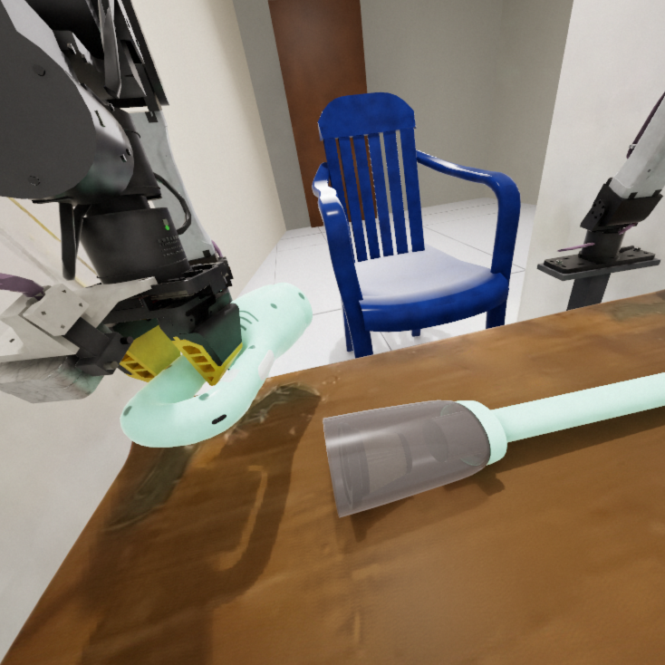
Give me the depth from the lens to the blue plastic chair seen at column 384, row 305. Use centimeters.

60.1

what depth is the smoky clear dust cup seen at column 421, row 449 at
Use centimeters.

23.0

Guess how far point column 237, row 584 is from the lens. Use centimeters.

24.0

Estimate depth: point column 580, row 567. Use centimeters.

19.8

